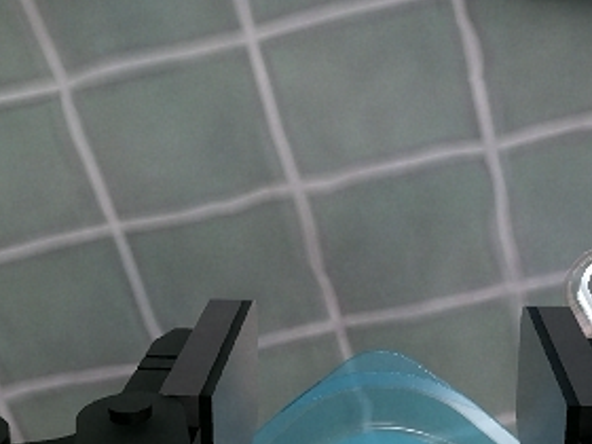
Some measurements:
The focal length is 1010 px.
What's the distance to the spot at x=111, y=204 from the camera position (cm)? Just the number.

25.5

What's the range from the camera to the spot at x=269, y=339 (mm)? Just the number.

266

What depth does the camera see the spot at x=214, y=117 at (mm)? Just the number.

243

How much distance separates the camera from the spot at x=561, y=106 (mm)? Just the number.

234

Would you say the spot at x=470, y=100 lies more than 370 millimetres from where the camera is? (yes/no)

no

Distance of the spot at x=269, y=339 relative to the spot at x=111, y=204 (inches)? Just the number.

2.1

